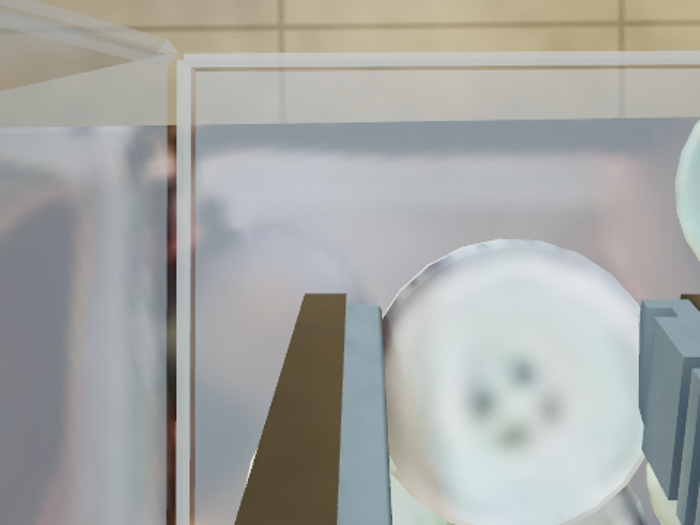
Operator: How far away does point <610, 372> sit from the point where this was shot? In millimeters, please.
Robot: Its depth is about 88 millimeters.
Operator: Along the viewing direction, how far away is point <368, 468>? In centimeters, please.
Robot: Looks like 6.1 centimeters.
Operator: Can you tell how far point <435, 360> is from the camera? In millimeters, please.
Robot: Estimated at 88 millimeters.
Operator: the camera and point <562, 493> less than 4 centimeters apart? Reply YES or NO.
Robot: NO.
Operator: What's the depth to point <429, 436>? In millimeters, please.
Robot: 88 millimeters.
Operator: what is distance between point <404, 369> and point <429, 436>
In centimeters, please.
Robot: Around 0.6 centimeters.
